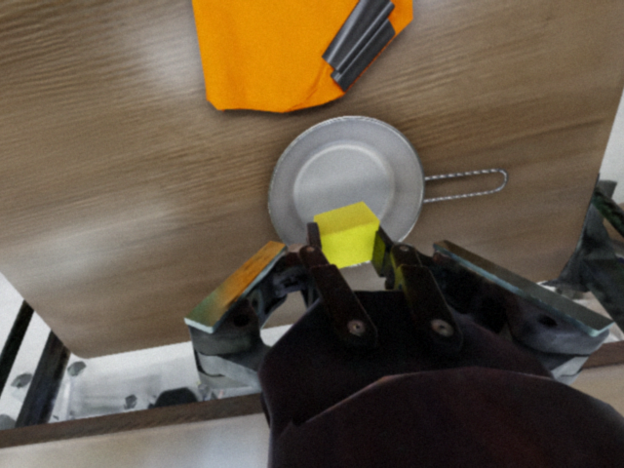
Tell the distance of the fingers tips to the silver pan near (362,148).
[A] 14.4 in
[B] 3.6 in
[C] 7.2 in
[B]
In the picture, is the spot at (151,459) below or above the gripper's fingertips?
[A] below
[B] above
[A]
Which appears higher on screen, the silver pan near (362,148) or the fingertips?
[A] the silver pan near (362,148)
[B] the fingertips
[A]
